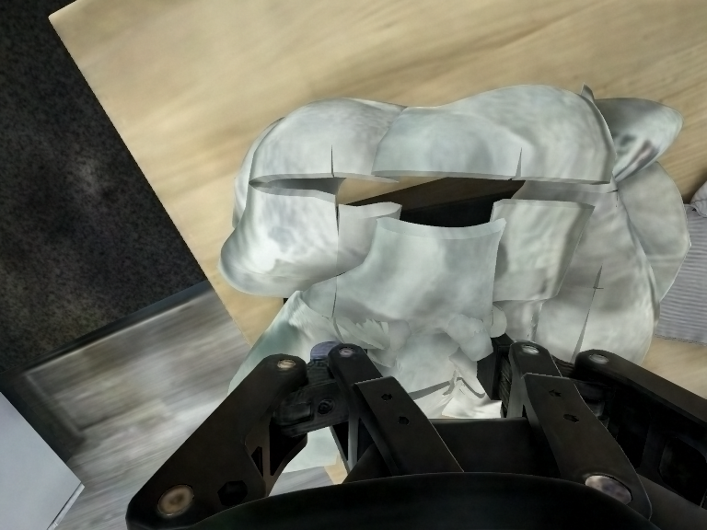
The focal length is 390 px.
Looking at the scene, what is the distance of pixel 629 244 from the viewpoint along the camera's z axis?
0.154m

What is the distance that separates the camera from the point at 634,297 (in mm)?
158

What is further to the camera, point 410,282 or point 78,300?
point 78,300

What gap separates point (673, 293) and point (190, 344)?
1.249 m

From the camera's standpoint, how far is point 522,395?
3.94 inches

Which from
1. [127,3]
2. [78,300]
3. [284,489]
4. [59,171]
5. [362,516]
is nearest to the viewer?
[362,516]

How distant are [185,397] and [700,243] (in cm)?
139.9

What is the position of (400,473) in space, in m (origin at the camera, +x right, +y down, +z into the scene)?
(0.009, 0.038, 0.070)

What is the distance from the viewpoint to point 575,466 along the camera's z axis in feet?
0.231

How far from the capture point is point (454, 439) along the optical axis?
0.086 m

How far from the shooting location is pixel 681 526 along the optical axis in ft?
0.219

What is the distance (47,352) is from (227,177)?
1382 millimetres

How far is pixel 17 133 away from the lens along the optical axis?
1009mm

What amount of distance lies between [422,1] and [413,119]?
0.394 ft

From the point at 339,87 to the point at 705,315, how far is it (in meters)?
0.286

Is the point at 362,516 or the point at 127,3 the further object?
the point at 127,3

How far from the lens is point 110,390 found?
4.217 feet

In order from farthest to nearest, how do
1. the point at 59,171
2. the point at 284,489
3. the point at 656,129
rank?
the point at 284,489 → the point at 59,171 → the point at 656,129

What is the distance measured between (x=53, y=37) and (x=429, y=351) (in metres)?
1.244

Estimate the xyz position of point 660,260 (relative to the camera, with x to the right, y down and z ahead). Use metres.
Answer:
(0.135, -0.002, 0.170)

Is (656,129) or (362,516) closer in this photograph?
(362,516)

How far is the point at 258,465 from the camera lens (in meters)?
0.094

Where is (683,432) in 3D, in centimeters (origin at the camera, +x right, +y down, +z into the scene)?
(7.9, 4.0, 9.3)
